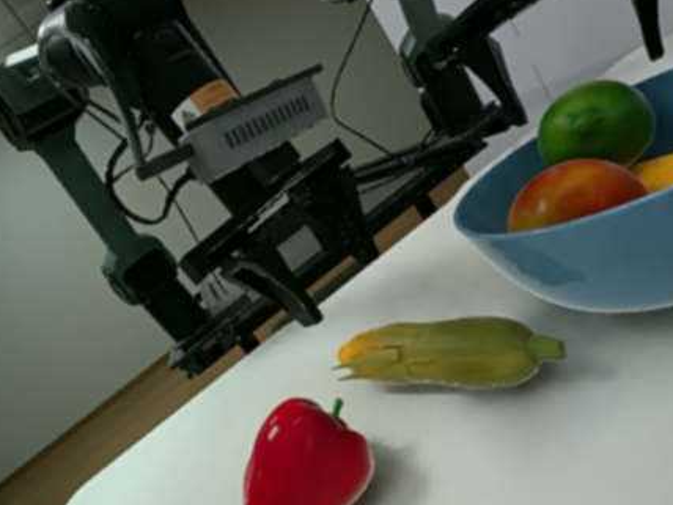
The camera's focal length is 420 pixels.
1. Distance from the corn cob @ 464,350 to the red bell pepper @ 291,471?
13.6 centimeters.
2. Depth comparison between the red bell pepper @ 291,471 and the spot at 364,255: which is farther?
The spot at 364,255.
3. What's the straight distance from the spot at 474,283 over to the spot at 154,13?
35.6 centimeters.
